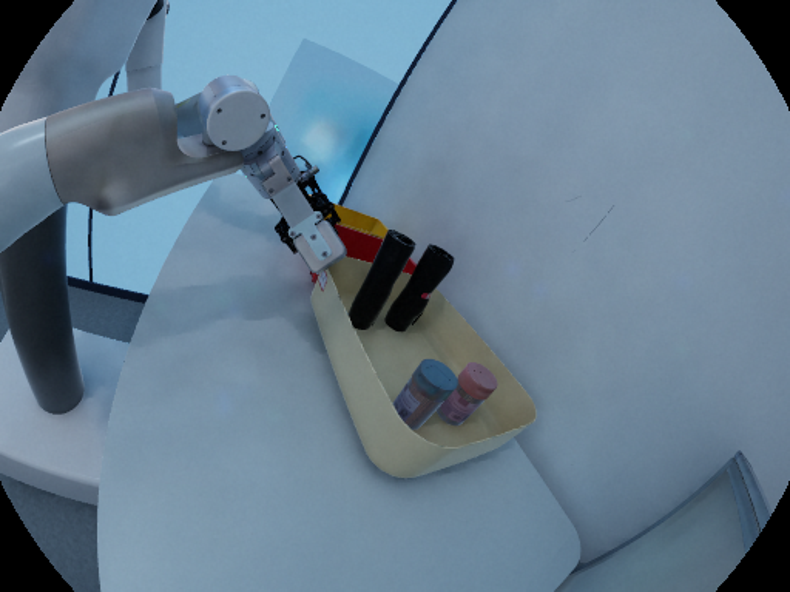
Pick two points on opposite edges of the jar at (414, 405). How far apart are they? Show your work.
Actual span ≈ 4.6 cm
Edge pixels: (399, 393), (430, 417)
Span in pixels = √((430 - 399)² + (417 - 393)²) = 39 px
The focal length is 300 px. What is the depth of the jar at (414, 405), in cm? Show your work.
Distance = focal length · actual span / span in pixels = 300 · 4.6 / 39 = 35.4 cm
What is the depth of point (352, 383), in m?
0.313
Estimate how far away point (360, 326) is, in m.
0.470
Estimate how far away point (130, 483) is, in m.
0.135
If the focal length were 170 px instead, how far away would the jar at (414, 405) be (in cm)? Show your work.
Distance = focal length · actual span / span in pixels = 170 · 4.6 / 39 = 20.1 cm
